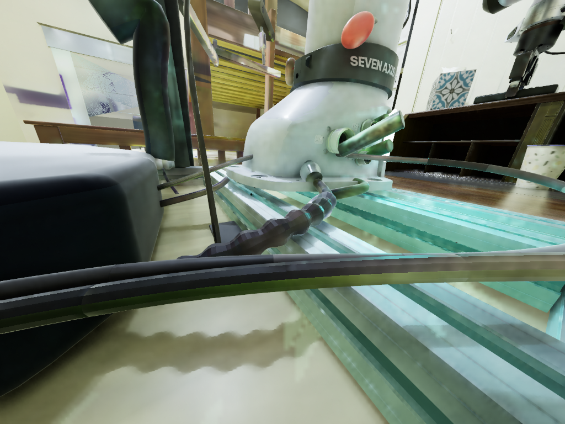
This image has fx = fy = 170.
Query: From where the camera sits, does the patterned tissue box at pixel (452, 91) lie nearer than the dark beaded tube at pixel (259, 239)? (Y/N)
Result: N
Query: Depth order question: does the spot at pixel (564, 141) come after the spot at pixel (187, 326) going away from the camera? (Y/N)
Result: Y
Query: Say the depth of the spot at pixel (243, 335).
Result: Depth: 80mm.
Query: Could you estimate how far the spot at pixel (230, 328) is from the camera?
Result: The camera is 83mm from the spot at pixel (230, 328).
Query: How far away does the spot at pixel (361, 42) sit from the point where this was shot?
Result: About 152mm from the camera.
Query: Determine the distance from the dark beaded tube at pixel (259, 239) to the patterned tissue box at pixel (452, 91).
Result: Looks like 1036mm.
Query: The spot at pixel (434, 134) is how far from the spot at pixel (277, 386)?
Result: Looks like 1261mm.
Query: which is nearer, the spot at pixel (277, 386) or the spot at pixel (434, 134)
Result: The spot at pixel (277, 386) is closer to the camera.
